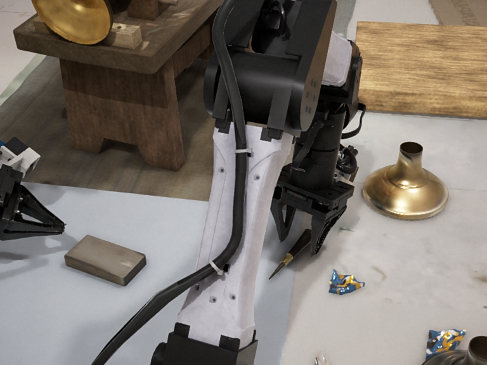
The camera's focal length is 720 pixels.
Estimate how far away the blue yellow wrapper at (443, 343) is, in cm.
86.8
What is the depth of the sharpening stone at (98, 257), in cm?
102.4
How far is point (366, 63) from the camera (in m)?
1.339
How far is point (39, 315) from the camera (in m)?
0.897
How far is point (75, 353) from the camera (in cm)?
84.6
